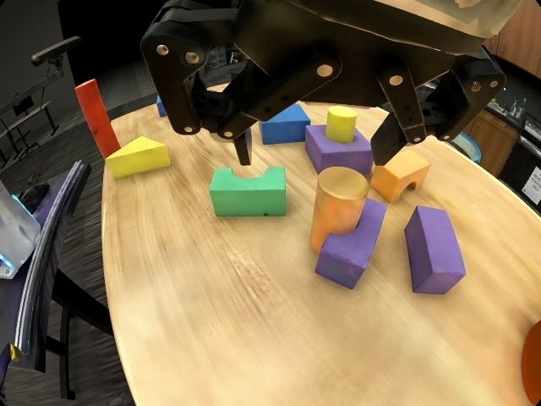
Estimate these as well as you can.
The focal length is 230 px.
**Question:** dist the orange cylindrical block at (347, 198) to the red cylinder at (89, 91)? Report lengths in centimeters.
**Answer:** 37.2 centimeters.

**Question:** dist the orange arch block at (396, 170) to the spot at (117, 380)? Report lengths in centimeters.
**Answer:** 144.5 centimeters.

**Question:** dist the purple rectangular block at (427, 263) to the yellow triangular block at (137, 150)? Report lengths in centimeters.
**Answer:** 36.9 centimeters.

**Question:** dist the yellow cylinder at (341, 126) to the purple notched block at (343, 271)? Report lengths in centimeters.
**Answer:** 17.5 centimeters.

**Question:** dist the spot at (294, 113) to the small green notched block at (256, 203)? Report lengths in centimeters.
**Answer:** 19.4 centimeters.

